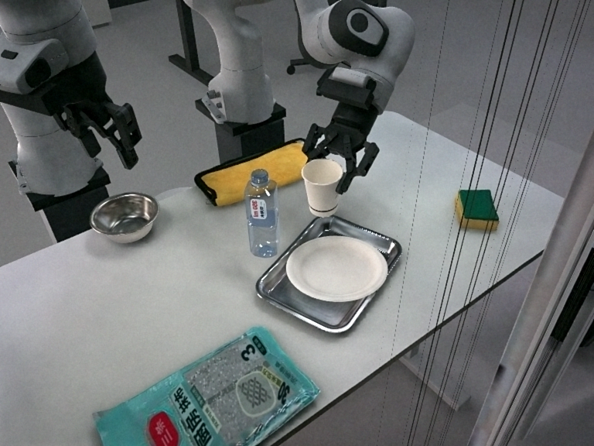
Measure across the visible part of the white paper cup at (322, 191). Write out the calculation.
Physical size ≈ 10.6 cm
Edge pixels: (322, 158), (322, 216)
Apparent size = 216 − 158 = 58 px
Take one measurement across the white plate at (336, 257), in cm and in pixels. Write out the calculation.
Physical size ≈ 18.1 cm
Edge pixels: (286, 269), (387, 269)
Apparent size = 387 − 286 = 101 px
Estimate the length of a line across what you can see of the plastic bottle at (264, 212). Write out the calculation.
Physical size ≈ 5.8 cm
Edge pixels: (245, 214), (278, 212)
Apparent size = √((278 − 245)² + (214 − 212)²) = 33 px
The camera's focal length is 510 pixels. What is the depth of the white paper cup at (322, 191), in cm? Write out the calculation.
Depth = focal length × physical size ÷ apparent size = 510 × 10.6 ÷ 58 = 93.2 cm
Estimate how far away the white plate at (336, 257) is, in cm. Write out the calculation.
Depth = focal length × physical size ÷ apparent size = 510 × 18.1 ÷ 101 = 91.4 cm
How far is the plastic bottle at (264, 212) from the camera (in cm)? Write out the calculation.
Depth = focal length × physical size ÷ apparent size = 510 × 5.8 ÷ 33 = 89.6 cm
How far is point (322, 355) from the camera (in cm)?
79.9
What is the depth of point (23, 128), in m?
1.02
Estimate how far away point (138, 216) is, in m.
1.07
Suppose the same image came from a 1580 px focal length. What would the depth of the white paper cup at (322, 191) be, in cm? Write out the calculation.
Depth = focal length × physical size ÷ apparent size = 1580 × 10.6 ÷ 58 = 288.8 cm
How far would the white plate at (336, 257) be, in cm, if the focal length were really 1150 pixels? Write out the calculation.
Depth = focal length × physical size ÷ apparent size = 1150 × 18.1 ÷ 101 = 206.1 cm
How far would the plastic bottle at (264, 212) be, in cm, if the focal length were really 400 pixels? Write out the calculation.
Depth = focal length × physical size ÷ apparent size = 400 × 5.8 ÷ 33 = 70.3 cm
